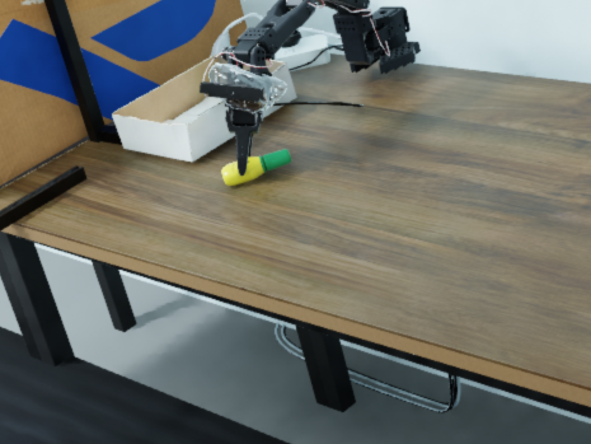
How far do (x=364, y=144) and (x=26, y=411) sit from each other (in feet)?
2.189

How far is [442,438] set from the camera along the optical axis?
263.0 cm

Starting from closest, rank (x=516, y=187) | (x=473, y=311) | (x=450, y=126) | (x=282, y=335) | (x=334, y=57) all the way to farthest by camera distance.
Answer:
1. (x=473, y=311)
2. (x=516, y=187)
3. (x=450, y=126)
4. (x=334, y=57)
5. (x=282, y=335)

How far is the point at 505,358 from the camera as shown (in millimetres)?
1451

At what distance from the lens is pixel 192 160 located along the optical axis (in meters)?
2.090

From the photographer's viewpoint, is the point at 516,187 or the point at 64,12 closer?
the point at 516,187

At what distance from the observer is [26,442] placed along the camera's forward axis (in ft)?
6.877

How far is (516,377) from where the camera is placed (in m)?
1.441

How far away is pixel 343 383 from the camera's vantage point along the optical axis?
276.4cm

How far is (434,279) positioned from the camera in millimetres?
1628

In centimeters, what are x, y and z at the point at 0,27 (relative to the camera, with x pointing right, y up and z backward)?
(-44.8, 29.5, -215.5)

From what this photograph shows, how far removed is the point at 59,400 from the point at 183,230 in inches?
17.30

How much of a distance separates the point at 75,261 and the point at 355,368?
1050mm

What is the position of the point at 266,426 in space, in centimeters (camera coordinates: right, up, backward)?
(-5.7, -40.2, -279.8)

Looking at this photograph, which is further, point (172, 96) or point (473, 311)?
point (172, 96)

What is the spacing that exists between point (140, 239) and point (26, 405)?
43.7 cm

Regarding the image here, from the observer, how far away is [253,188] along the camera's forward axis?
1.967m
